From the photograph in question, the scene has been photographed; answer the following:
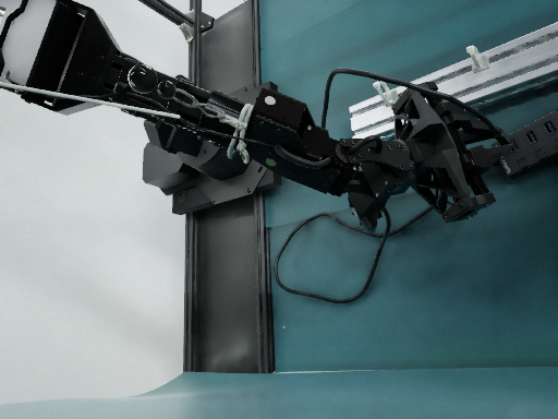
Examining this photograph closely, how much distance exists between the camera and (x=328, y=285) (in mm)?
711

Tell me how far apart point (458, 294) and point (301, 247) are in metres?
0.251

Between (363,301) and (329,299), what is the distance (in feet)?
0.159

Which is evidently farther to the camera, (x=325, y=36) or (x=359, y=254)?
(x=325, y=36)

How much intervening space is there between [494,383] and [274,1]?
2.426ft

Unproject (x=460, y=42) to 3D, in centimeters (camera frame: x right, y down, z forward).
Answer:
(24.8, -22.9, 65.9)

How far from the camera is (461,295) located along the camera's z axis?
592 millimetres

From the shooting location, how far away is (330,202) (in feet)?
2.421

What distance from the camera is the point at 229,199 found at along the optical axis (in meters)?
0.822

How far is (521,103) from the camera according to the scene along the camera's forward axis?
0.593m

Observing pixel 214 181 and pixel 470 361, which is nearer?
pixel 470 361

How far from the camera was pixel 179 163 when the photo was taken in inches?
33.56

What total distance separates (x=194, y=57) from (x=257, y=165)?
35.1cm

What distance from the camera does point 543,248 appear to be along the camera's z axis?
546mm

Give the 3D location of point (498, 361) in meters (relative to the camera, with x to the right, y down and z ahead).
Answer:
(0.252, 0.174, 0.552)

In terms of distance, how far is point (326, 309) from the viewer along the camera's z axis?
0.706m

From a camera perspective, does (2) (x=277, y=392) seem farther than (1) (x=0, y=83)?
Yes
